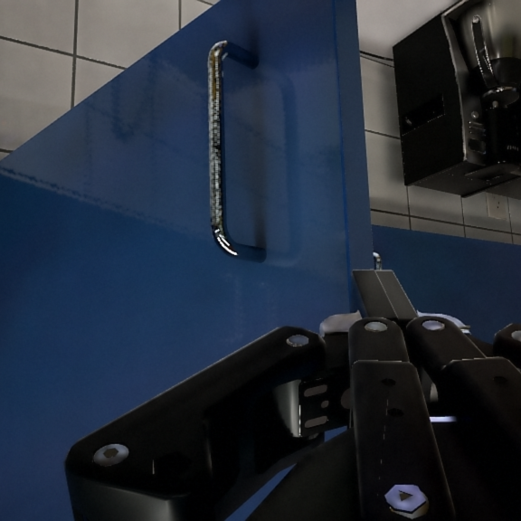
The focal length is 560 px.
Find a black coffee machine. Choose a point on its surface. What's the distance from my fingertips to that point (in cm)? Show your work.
Where the fingertips would meet: pixel (370, 300), depth ≈ 17.4 cm
Black coffee machine: pixel (452, 156), depth ≈ 118.1 cm
Forward = object depth - fingertip depth = 118.1 - 17.4 = 100.7 cm
Right of the fingertips ≈ 34.0 cm
Down from the fingertips ≈ -23.3 cm
Distance = √(forward² + right² + down²) = √(100.7² + 34.0² + (-23.3)²) = 108.8 cm
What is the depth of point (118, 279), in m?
0.356
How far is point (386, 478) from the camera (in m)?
0.076
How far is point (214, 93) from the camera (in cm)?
26.1
